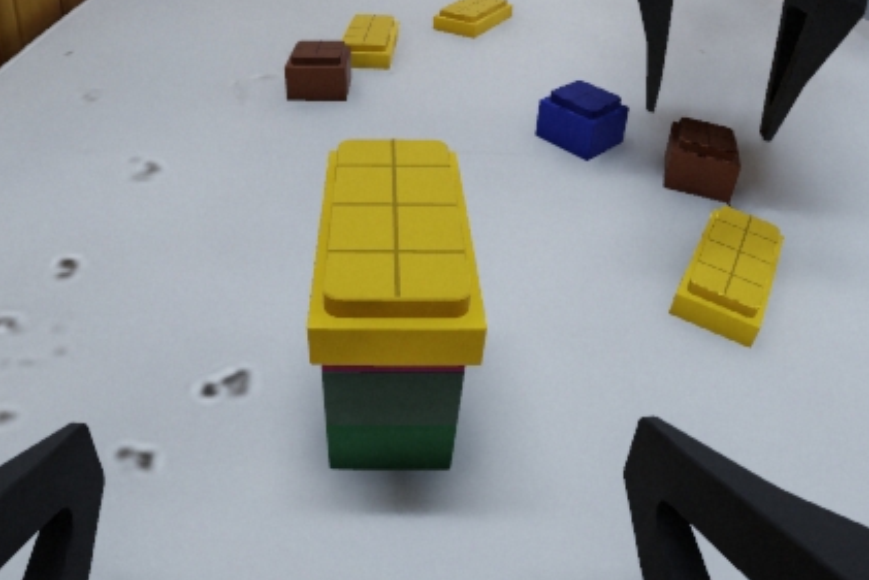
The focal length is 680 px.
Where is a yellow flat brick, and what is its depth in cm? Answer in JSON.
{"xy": [409, 294], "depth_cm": 11.7}
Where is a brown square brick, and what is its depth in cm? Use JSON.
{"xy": [698, 172], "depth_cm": 26.8}
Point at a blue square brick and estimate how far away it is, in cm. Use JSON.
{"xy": [581, 118], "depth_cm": 29.0}
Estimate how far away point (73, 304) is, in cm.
22.4
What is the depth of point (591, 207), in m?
0.267
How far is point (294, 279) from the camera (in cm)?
23.3
